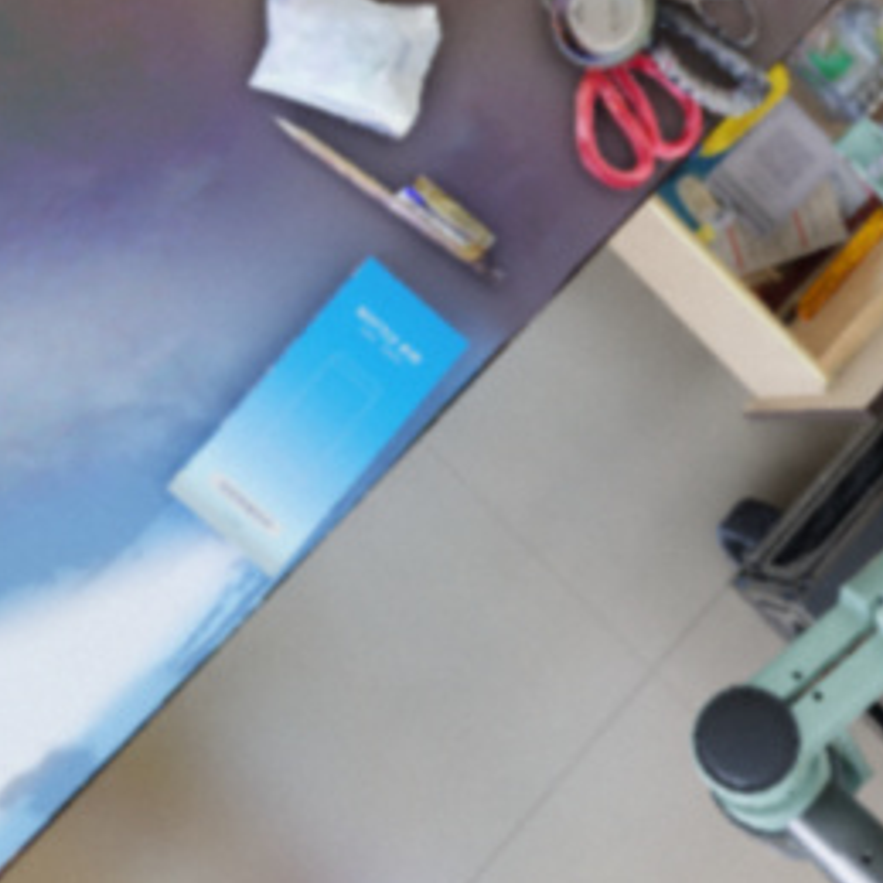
<question>Tell me the width of the blue box located at (281, 468) in the real world. Roughly is fine. Spell it out.</question>
<answer>eight centimetres</answer>
<question>How long do you think the blue box located at (281, 468) is? Roughly is fine. Spell it out.</question>
<answer>seventeen centimetres</answer>
<question>Depth of the large scissors located at (676, 73) from the viewer? Roughly is fine. Spell it out.</question>
<answer>eighty-one centimetres</answer>
